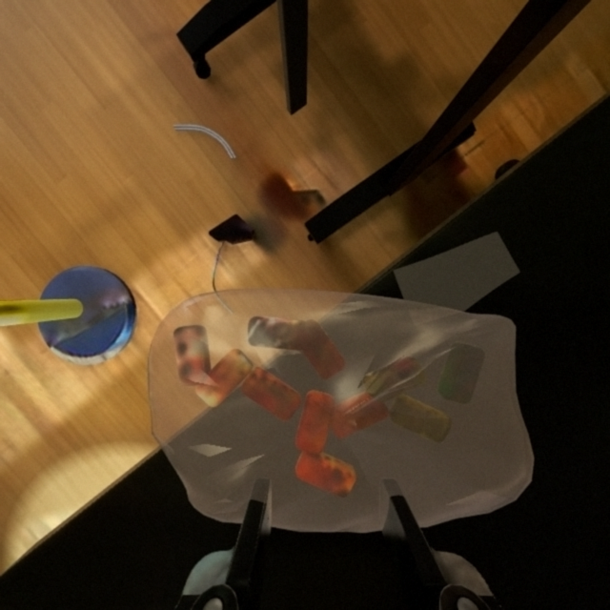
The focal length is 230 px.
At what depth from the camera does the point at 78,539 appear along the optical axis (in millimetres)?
105

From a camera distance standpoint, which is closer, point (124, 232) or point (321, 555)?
point (321, 555)

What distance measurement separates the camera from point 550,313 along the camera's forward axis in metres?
0.100

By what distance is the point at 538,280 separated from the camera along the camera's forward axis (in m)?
0.099

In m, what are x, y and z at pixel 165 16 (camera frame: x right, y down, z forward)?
(-0.454, -0.937, 0.748)

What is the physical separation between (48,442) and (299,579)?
4.020 ft

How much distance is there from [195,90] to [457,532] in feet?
3.709

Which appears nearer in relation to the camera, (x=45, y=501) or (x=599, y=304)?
(x=599, y=304)

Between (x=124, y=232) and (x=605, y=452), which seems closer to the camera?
(x=605, y=452)

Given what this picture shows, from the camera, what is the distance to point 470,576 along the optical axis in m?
0.067

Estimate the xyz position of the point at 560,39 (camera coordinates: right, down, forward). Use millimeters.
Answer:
(838, -869, 753)

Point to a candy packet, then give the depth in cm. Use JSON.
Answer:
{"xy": [358, 372], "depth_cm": 8.1}

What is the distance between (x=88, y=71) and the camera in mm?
757

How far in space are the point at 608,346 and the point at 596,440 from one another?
0.141 feet

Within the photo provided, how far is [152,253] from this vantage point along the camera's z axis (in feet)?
2.591

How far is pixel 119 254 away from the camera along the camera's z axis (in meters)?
0.790

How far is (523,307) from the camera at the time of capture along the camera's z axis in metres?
0.100

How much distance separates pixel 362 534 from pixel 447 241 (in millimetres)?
137
